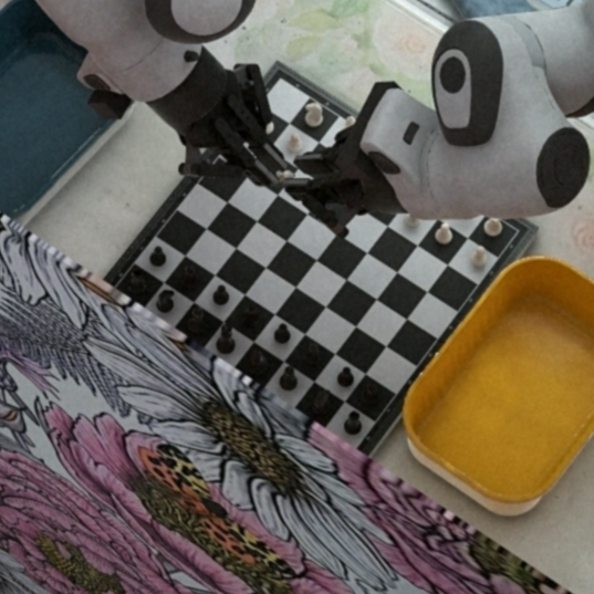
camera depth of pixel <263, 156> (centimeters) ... 371
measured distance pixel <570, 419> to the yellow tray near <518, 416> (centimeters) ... 5
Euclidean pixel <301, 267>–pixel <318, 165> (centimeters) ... 18
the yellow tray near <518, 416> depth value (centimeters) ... 380
